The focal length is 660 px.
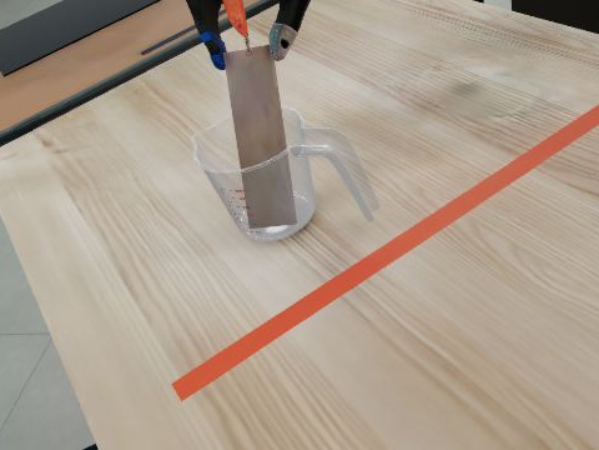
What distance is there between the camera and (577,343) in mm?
416

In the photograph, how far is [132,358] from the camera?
0.505m

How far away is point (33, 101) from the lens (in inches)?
36.16

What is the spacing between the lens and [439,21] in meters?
0.789

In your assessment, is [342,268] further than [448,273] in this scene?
Yes

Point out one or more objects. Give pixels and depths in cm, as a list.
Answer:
- mat (39, 34): 112.4 cm
- clear empty measuring cup (271, 198): 52.4 cm
- metal sheet (270, 138): 55.5 cm

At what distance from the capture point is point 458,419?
39.7cm

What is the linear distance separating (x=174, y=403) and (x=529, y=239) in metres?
0.284

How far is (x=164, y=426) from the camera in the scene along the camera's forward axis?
0.449m

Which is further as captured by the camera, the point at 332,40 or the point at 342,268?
the point at 332,40

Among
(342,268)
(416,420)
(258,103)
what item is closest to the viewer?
(416,420)

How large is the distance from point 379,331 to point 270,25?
0.580m

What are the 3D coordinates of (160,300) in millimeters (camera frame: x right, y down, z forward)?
(-116, 63, 546)

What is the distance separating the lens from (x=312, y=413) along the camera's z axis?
0.427 m

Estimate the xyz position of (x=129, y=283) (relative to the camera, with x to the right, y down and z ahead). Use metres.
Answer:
(-0.149, 0.051, 0.574)

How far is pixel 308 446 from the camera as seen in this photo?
1.342 feet

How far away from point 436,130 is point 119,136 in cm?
38.0

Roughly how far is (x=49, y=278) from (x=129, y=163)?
6.89 inches
